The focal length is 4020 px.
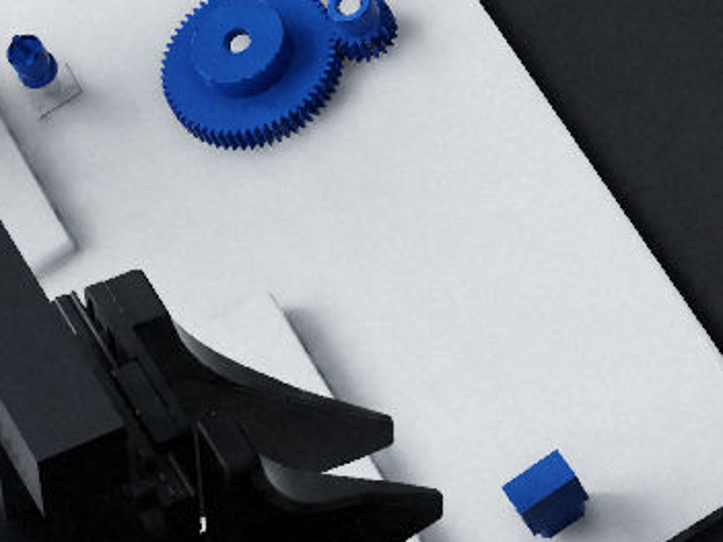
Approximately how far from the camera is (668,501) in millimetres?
1250

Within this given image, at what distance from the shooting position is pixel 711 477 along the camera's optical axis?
124.9cm

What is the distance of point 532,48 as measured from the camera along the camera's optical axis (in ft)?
4.46

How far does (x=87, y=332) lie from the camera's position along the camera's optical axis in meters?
1.13

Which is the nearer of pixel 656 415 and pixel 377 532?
pixel 377 532

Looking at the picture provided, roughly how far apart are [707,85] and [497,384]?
12.7 centimetres

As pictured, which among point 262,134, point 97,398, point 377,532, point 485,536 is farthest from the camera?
point 262,134

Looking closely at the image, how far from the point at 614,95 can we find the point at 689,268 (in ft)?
0.24

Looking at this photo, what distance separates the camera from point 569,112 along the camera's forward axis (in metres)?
1.34

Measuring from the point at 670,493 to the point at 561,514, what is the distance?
0.116 ft

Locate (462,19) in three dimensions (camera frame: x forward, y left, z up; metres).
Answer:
(1.366, -0.034, 0.085)

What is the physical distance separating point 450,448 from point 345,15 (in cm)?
16.3

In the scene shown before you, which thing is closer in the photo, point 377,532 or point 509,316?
point 377,532

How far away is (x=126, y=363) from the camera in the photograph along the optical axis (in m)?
1.13

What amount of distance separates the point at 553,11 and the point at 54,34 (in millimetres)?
181

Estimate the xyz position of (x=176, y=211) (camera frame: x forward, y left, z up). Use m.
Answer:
(1.363, 0.063, 0.020)

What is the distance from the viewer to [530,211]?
1.32 m

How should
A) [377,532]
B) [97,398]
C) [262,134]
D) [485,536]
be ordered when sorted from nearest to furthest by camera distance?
[97,398] → [377,532] → [485,536] → [262,134]

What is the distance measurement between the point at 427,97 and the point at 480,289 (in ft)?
0.26

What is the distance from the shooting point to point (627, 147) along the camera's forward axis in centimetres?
132.7

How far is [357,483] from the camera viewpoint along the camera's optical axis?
1164 mm

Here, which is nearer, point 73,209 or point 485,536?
point 485,536

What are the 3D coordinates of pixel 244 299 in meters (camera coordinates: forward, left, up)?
(1.337, 0.039, -0.010)
